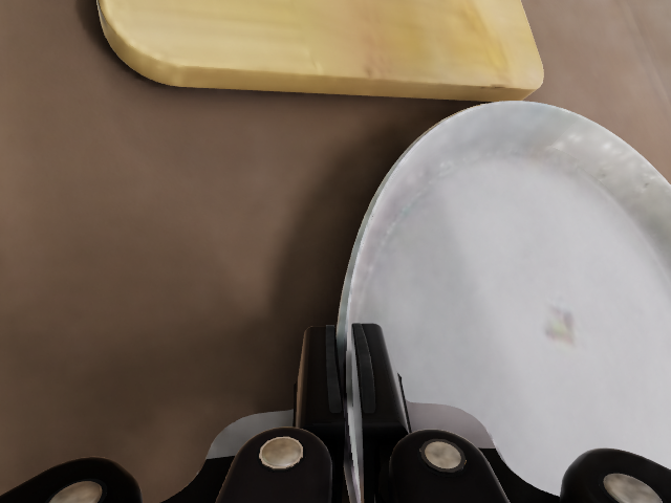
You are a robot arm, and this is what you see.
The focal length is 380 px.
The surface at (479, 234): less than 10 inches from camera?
Yes.
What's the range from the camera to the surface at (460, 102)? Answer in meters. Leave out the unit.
0.148
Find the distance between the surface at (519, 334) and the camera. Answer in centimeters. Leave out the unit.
12.6
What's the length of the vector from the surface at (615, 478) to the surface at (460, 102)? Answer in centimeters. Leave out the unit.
13.6
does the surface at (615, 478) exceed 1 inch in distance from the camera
Yes.
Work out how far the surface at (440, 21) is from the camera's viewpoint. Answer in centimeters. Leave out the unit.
13.5
